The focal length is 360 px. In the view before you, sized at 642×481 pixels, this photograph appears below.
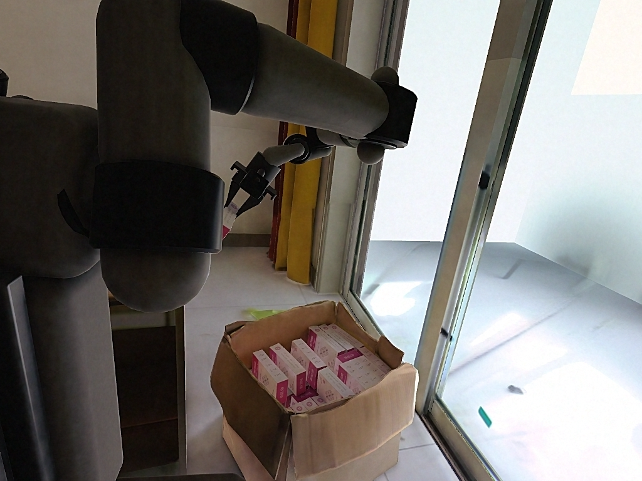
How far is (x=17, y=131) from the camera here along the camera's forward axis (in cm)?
24.1

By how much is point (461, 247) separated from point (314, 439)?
0.588 m

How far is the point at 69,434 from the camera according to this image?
321mm

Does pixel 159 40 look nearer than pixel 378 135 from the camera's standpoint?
Yes

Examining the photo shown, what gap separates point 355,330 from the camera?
1.030 m

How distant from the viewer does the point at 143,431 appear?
0.895 m

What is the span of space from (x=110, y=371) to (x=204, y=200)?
0.233 meters

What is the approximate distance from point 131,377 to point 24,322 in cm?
91.9

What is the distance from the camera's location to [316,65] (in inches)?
13.31

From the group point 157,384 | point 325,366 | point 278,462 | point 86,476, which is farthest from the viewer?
point 157,384

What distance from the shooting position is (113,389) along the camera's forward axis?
0.385 metres

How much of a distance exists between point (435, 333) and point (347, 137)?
776mm

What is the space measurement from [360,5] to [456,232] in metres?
0.987

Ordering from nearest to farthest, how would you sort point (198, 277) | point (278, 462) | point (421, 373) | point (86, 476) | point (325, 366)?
point (198, 277)
point (86, 476)
point (278, 462)
point (325, 366)
point (421, 373)

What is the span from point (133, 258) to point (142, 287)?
0.021 meters

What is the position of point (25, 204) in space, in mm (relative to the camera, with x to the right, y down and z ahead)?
(-206, -25, 254)

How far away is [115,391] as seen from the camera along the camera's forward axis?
1.283 feet

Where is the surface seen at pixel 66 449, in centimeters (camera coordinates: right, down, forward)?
(-22.6, 18.6, 32.4)

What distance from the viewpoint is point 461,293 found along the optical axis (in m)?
1.017

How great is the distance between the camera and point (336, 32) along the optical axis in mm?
1583

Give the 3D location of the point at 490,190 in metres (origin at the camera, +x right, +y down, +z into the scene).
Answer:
(0.425, -0.126, 0.914)

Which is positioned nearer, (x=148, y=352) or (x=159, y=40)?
(x=159, y=40)

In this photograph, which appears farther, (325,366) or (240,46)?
(325,366)
